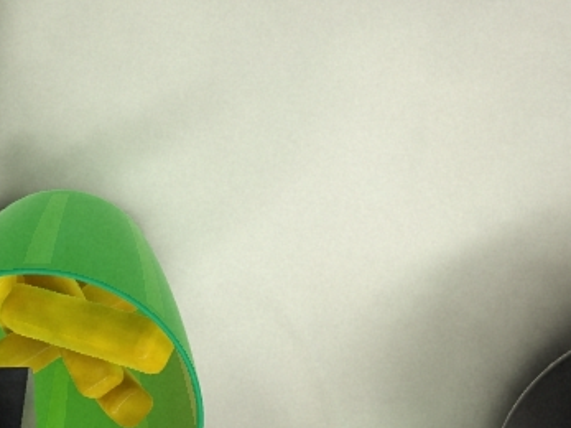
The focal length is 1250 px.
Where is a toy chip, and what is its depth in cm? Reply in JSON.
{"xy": [71, 326], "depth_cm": 30.9}
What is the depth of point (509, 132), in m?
0.346
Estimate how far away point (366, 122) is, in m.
0.347
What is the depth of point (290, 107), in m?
0.346
